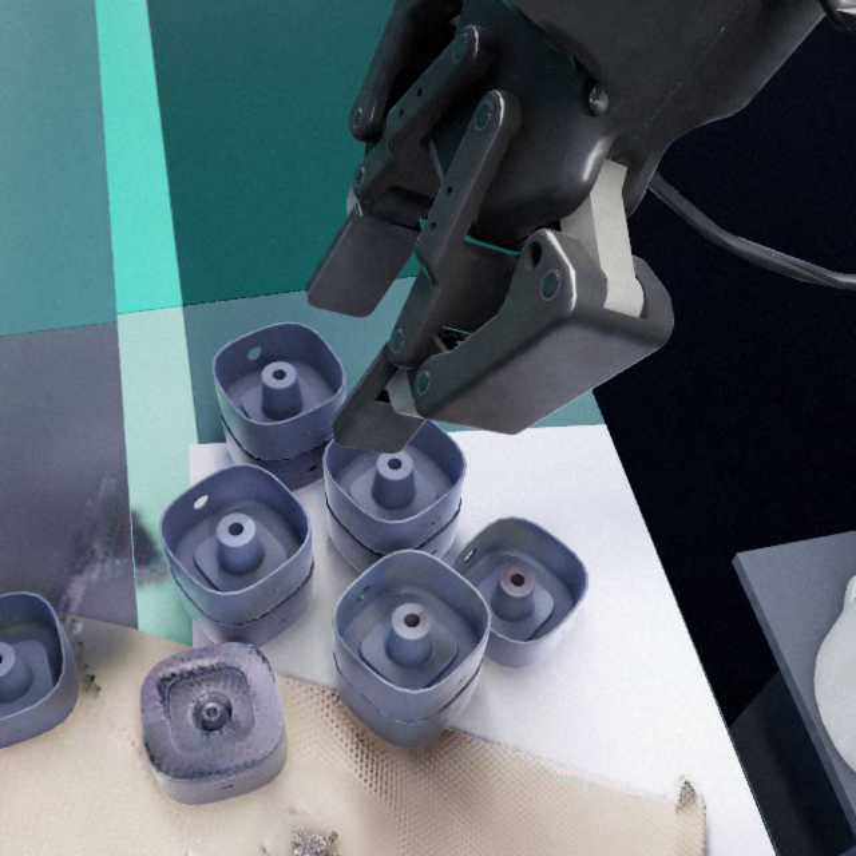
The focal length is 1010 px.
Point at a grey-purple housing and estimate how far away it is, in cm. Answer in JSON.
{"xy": [201, 756], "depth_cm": 56.6}
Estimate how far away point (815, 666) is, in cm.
64.9
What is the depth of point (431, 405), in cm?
22.6
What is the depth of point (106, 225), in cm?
88.6
